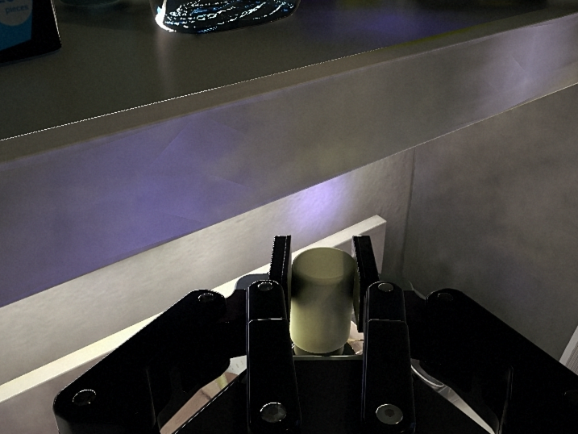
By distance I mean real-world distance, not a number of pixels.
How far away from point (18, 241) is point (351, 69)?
16.3 centimetres

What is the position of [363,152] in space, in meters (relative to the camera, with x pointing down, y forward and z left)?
(-0.035, 0.287, -0.041)

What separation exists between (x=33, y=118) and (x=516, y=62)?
0.283m

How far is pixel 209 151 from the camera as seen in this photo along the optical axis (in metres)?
0.228

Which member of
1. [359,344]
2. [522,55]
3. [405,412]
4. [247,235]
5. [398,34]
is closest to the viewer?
[405,412]

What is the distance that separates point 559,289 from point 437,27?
1.462ft

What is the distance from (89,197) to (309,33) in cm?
17.3

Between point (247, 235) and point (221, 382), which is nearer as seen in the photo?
point (221, 382)

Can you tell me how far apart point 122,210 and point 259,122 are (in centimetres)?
7.1

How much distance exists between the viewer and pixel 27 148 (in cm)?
18.9

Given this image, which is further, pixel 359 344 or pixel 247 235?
pixel 359 344

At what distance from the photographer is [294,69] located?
257mm

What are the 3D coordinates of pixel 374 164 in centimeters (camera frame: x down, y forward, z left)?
(-7.9, 78.1, -12.7)

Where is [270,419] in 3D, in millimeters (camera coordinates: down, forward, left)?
(44, 115, 4)

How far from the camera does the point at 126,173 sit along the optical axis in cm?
20.9

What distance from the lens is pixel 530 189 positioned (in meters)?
0.625

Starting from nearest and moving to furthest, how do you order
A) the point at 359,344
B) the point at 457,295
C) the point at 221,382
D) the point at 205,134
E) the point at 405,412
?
the point at 405,412
the point at 457,295
the point at 205,134
the point at 221,382
the point at 359,344

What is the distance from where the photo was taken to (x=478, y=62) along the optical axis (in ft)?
1.023

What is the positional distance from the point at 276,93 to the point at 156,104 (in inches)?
2.03

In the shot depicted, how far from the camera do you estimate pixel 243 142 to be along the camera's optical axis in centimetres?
23.6

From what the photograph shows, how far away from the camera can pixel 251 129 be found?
235mm

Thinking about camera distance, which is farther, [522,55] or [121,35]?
[522,55]

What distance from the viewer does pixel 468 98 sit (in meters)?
0.322
